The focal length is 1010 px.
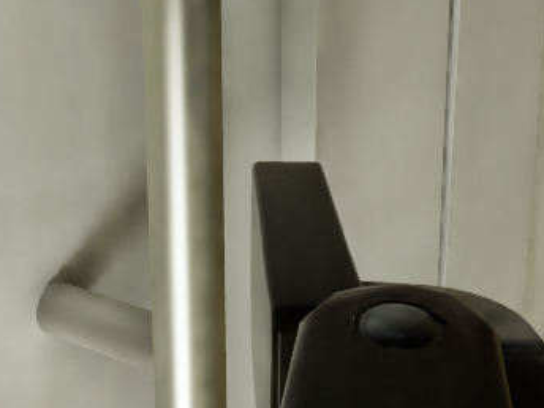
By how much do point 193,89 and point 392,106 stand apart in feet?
0.397

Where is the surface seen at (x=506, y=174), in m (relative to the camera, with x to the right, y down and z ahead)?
(0.076, -0.010, 0.334)

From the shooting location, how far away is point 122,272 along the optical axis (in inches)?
7.86

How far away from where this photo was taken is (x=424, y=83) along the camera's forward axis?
0.274 metres

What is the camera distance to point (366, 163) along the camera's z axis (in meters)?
0.254

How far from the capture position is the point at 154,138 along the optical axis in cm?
15.2

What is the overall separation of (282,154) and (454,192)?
0.269ft

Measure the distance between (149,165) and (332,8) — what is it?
9.0 centimetres

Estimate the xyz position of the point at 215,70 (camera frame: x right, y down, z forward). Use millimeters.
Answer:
(-8, -20, 150)

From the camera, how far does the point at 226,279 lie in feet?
0.754

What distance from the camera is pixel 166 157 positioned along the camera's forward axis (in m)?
0.151

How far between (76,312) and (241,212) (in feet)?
0.206

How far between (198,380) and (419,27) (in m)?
0.137

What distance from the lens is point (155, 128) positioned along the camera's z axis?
5.95 inches

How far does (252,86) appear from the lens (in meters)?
0.225

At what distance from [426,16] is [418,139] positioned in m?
0.033

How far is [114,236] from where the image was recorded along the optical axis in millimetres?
196

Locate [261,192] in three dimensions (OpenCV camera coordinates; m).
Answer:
(-0.001, -0.001, 0.093)
